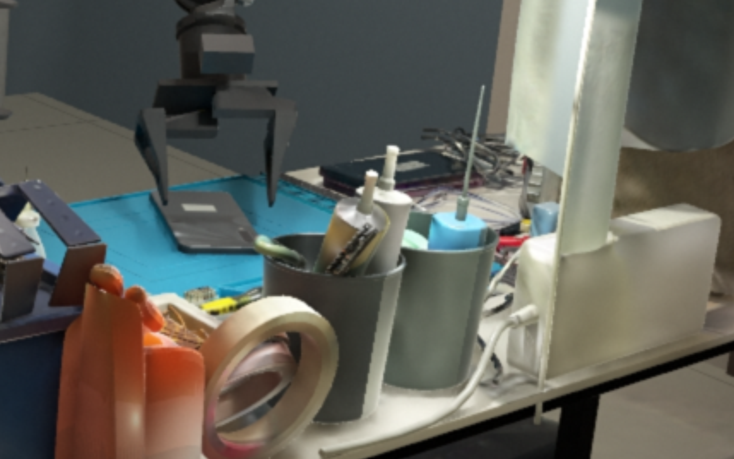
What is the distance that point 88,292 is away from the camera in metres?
1.141

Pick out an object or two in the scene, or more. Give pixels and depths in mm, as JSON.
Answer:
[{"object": "dark phone", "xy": [211, 214], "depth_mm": 1706}, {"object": "masking tape roll", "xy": [293, 317], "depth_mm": 1209}]

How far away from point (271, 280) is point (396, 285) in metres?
0.085

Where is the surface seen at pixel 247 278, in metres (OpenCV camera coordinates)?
(-0.097, 0.039, 1.572)

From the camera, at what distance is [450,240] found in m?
1.367

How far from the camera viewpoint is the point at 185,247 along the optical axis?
63.80 inches

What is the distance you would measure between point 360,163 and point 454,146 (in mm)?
139

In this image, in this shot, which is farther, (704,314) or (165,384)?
(704,314)

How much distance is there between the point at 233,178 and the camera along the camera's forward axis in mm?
1848

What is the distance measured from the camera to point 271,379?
1.283 metres

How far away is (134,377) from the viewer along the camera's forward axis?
1136 millimetres

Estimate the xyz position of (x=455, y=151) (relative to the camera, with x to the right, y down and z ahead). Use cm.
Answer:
(9.2, -8.1, 200.5)

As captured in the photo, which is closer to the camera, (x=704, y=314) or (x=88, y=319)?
(x=88, y=319)

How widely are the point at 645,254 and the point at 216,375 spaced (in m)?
0.440

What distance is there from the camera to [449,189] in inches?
74.67

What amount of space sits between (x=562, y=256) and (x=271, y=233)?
368 mm

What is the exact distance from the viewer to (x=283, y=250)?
1304 mm
